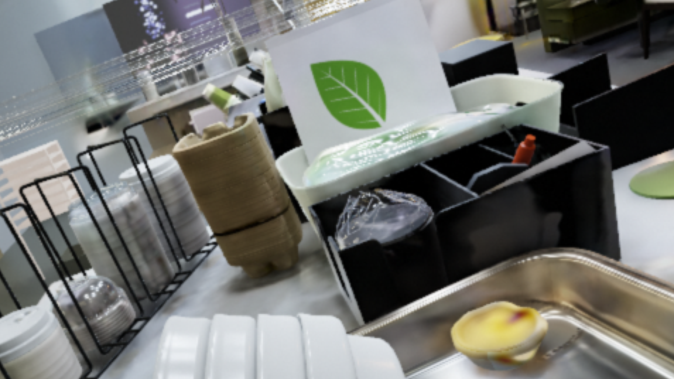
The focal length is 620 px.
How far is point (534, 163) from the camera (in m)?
0.634
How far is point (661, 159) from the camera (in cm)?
69.1
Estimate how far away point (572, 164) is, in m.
0.505
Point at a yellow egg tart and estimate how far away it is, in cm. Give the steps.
Location: (506, 344)
Endpoints: (455, 325), (539, 346)
Span in the image = sqrt((539 - 455)^2 + (346 - 325)^2) = 87 px
Real span ≈ 6.7 cm
Depth = focal length * real span / span in the image = 620 * 6.7 / 87 = 47.7 cm
